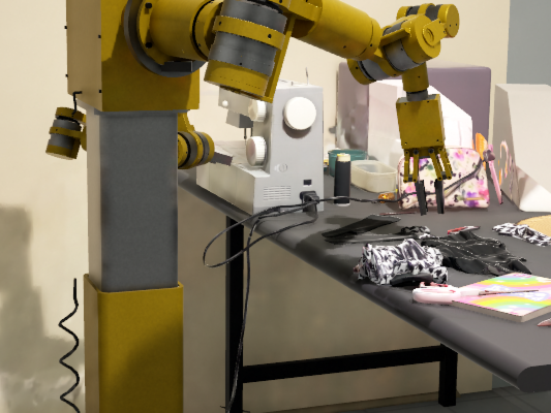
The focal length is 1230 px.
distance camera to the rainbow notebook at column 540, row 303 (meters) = 1.97
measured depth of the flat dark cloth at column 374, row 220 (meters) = 2.65
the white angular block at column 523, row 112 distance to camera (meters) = 2.94
